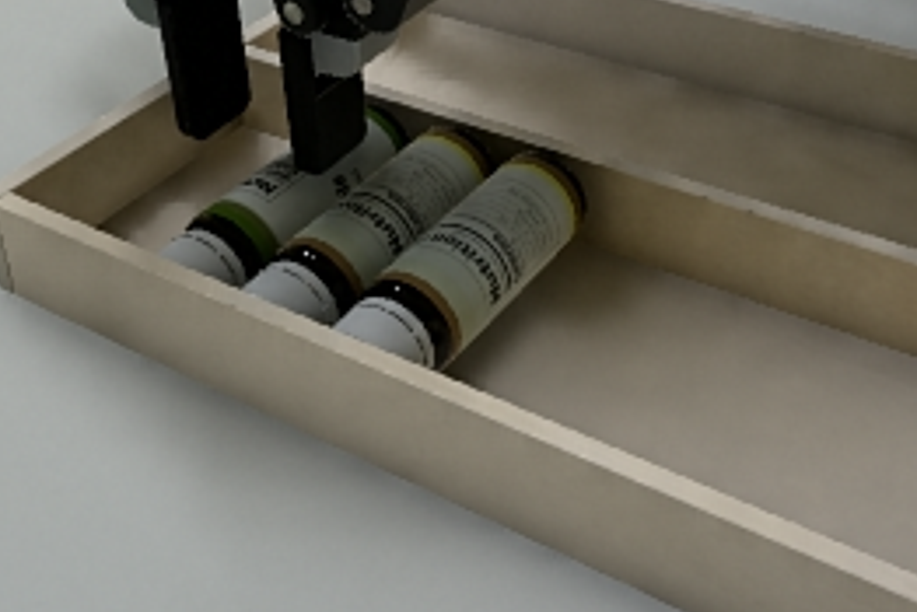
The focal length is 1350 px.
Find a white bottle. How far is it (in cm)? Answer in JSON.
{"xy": [432, 285], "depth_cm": 27.7}
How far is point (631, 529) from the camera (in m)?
0.236
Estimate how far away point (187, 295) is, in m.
0.280
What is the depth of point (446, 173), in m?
0.314
